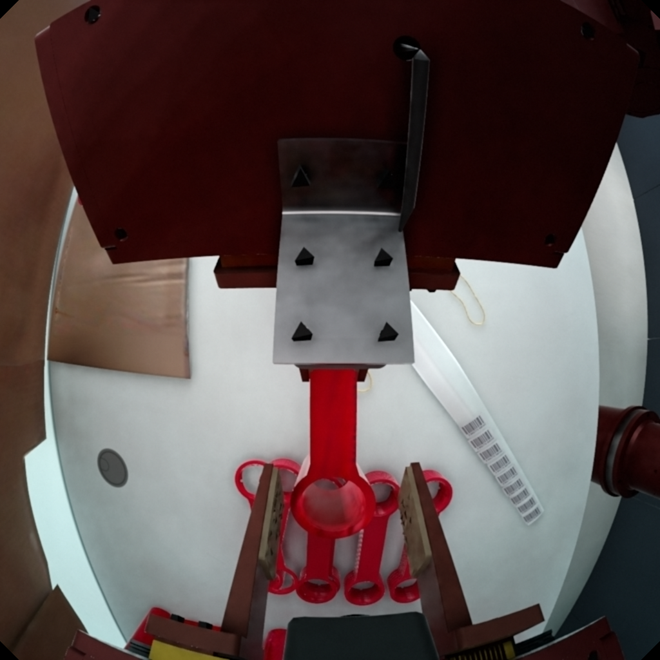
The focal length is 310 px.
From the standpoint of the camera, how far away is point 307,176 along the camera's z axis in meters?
0.061

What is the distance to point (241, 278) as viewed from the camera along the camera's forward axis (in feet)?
0.290

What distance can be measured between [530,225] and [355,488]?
0.566 feet

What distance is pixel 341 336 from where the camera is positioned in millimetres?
59

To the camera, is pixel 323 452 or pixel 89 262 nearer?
pixel 323 452

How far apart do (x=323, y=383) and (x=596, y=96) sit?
144mm

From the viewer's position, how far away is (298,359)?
58mm

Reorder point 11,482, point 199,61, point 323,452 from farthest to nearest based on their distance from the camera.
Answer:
point 11,482
point 323,452
point 199,61

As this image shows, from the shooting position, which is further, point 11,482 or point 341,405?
point 11,482

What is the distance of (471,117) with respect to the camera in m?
0.050

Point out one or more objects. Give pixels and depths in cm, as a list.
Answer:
- white barcode label strip (429, 354): 26.2 cm
- flat red bar (322, 546): 23.0 cm

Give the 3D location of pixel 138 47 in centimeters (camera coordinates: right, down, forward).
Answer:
(-3.8, -5.6, 3.5)

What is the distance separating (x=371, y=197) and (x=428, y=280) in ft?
0.115

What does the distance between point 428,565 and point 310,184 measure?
11.1cm

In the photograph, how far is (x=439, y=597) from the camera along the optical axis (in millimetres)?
62

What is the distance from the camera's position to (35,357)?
0.794 ft

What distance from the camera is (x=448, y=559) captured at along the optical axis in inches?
2.82

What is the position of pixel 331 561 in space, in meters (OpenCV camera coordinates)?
(0.001, 0.211, 0.232)
